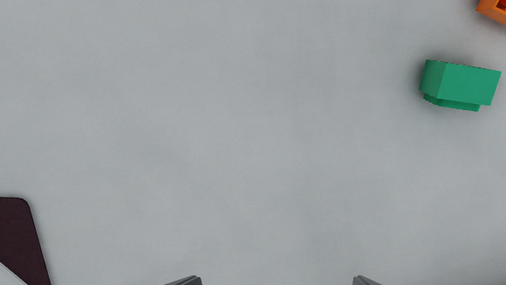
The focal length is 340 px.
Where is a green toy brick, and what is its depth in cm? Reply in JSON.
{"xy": [456, 87], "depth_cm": 19.1}
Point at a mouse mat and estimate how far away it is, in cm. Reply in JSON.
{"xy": [8, 222], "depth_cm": 25.7}
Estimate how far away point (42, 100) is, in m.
0.23
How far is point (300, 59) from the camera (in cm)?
21.7
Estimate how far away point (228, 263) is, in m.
0.27
